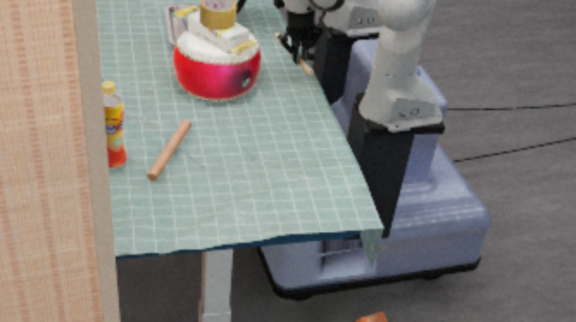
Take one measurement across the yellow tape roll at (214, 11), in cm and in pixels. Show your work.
True span ~ 9.2 cm
Edges: (200, 13), (235, 13)
Apparent span = 235 - 200 = 35 px
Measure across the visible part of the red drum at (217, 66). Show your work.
True span ~ 23.0 cm
Edges: (174, 65), (260, 67)
Apparent span = sqrt((260 - 174)**2 + (67 - 65)**2) = 86 px
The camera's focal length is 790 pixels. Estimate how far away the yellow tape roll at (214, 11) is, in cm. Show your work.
Distance from the camera = focal length * true span / apparent span = 790 * 9.2 / 35 = 207.7 cm
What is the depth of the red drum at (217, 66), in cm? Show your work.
Distance from the camera = focal length * true span / apparent span = 790 * 23.0 / 86 = 211.3 cm
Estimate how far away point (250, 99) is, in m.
2.155
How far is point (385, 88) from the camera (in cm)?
203.4
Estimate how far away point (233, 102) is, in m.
2.141
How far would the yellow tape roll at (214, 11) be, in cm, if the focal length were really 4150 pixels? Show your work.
Distance from the camera = focal length * true span / apparent span = 4150 * 9.2 / 35 = 1090.9 cm
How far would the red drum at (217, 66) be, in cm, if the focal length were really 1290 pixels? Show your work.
Distance from the camera = focal length * true span / apparent span = 1290 * 23.0 / 86 = 345.0 cm
